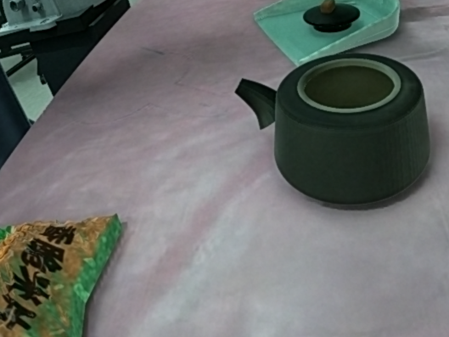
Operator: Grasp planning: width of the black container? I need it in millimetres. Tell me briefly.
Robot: It measures about 90 mm.
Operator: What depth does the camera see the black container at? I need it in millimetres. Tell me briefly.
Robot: Roughly 211 mm from the viewpoint.
